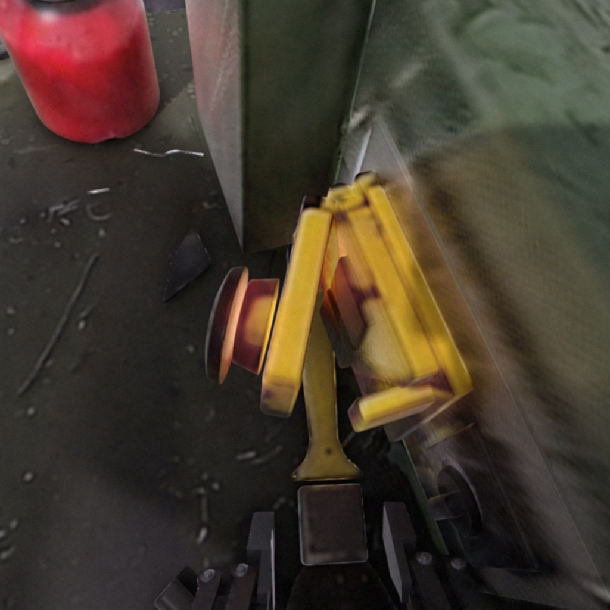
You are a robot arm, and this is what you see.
the thin metal shard @ (190, 261) depth (from camera): 0.254 m
deeper of the spot at pixel (423, 72) and the spot at pixel (589, 440): the spot at pixel (423, 72)
estimated 3D distance, the spot at pixel (584, 91) to the thin metal shard @ (190, 261): 0.187 m
the spot at pixel (518, 40) depth estimate: 0.106 m
distance from camera to the spot at pixel (584, 91): 0.102 m
